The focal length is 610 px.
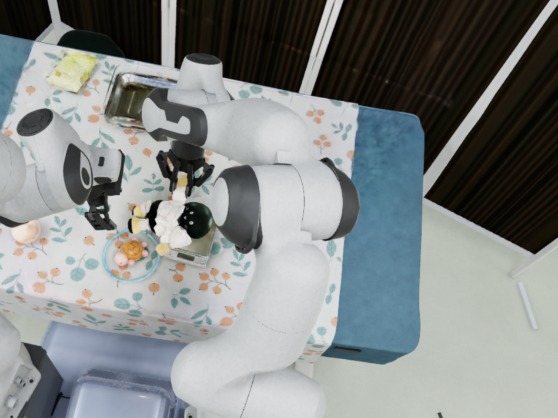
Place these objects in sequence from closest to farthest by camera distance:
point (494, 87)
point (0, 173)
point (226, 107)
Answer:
point (0, 173)
point (226, 107)
point (494, 87)

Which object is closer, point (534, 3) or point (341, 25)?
point (534, 3)

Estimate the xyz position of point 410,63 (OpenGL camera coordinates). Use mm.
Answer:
(385, 427, -1831)

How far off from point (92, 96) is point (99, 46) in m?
0.65

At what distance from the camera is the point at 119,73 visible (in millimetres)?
1665

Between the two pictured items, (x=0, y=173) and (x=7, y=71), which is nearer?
(x=0, y=173)

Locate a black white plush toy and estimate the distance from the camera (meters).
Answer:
(173, 211), 1.361 meters

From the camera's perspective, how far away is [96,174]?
1143 millimetres

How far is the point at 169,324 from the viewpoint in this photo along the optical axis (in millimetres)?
1417

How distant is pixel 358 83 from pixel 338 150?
0.40 metres

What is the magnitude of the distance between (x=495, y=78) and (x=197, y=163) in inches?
36.10

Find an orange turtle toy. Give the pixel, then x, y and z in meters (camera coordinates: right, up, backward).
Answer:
(130, 251), at (-0.346, -0.098, -1.396)

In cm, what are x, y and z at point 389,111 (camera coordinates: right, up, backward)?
(31.5, 27.6, -176.4)

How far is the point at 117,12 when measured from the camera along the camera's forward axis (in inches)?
85.04

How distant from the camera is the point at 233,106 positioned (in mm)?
956

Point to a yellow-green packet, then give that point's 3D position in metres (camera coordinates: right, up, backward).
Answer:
(76, 65), at (-0.549, 0.388, -1.637)

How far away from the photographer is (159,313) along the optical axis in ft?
4.49

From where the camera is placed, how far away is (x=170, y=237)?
4.495ft

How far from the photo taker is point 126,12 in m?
2.14

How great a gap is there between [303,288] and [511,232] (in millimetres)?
1647
